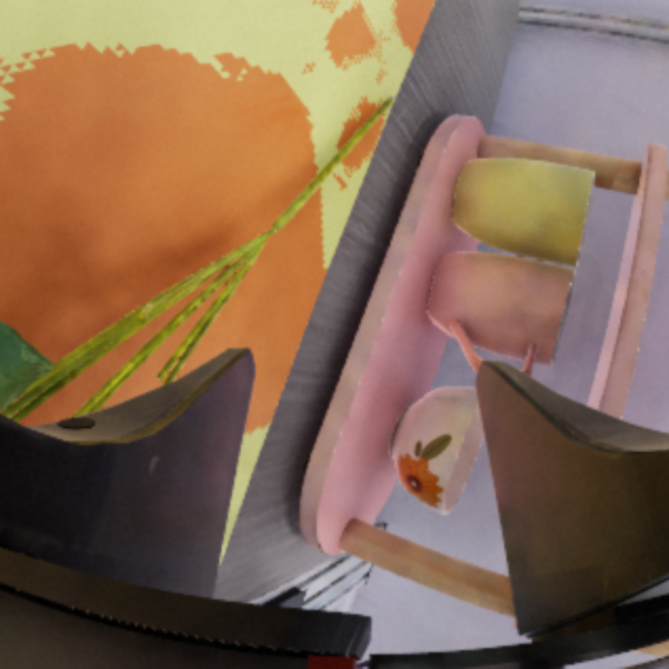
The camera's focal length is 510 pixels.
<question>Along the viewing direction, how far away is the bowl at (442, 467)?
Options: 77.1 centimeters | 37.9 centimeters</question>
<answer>37.9 centimeters</answer>
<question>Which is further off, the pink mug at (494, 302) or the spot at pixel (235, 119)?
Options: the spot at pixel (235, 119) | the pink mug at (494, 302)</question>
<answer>the pink mug at (494, 302)</answer>
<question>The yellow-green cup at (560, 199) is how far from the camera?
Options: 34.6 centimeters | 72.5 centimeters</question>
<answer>34.6 centimeters</answer>
